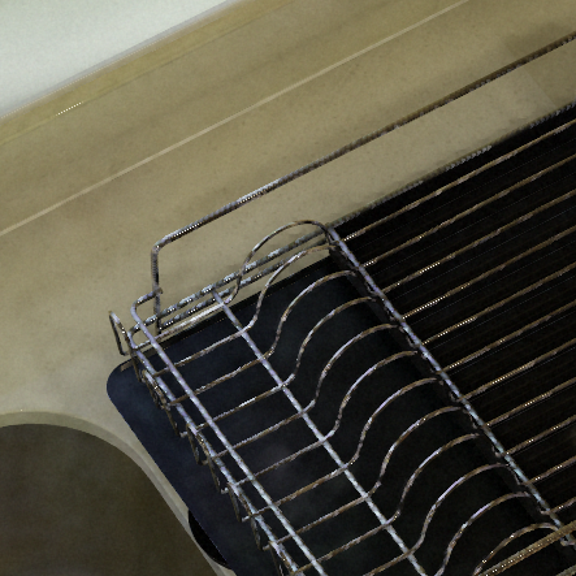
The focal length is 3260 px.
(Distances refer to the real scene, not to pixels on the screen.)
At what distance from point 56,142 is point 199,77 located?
117mm

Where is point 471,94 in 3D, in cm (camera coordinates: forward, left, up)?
(239.0, -13.4, 14.1)

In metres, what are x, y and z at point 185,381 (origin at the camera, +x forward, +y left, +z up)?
(2.115, 0.067, -0.061)

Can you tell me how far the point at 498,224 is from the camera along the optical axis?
7.340 ft

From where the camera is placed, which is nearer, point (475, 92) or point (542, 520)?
point (542, 520)

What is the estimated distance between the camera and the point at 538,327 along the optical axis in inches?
86.49

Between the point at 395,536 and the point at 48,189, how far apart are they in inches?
15.71

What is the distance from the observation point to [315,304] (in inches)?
87.55

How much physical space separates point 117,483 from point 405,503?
24.8cm

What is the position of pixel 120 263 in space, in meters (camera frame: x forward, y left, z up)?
(2.306, 0.118, 0.017)

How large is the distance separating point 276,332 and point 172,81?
8.20 inches

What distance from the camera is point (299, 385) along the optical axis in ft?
7.18

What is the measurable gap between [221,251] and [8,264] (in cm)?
15.1

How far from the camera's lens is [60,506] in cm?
234.8

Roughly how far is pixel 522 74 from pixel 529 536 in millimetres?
419

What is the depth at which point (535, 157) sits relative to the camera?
2.27m

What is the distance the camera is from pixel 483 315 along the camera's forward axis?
2179 millimetres

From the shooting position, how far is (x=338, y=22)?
236.3cm

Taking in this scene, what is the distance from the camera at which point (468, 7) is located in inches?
95.83
